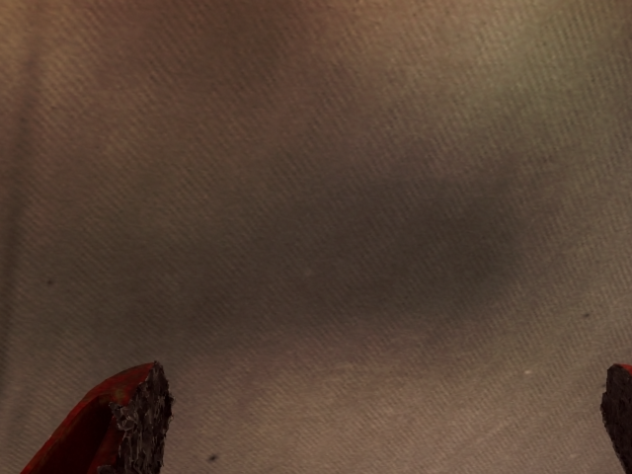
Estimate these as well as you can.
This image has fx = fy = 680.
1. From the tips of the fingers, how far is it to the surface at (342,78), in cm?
Around 5.4 cm, I'd say.
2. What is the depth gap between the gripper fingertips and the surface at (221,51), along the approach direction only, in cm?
2.9 cm more.
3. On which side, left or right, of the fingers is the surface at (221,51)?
Confirmed: left.
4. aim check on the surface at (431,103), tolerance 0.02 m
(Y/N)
N
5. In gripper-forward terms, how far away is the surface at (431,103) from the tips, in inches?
It's 1.4 in.
